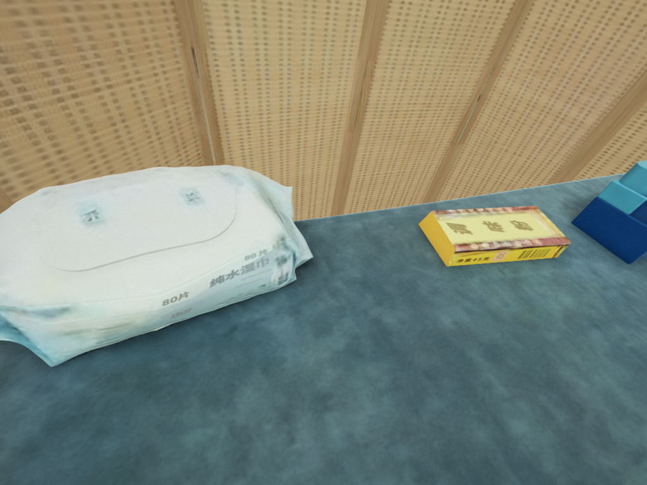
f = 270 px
Q: Which of these is closer to the viewer: pixel (326,474) or the dark blue long block at (608,233)?
A: pixel (326,474)
Q: Who's farther from the camera here, the light blue block at (624,188) or pixel (450,112)?
A: pixel (450,112)
Q: Compute the depth difference, the yellow box at (451,242) minus pixel (350,313). Roughly is fine.
A: 4cm
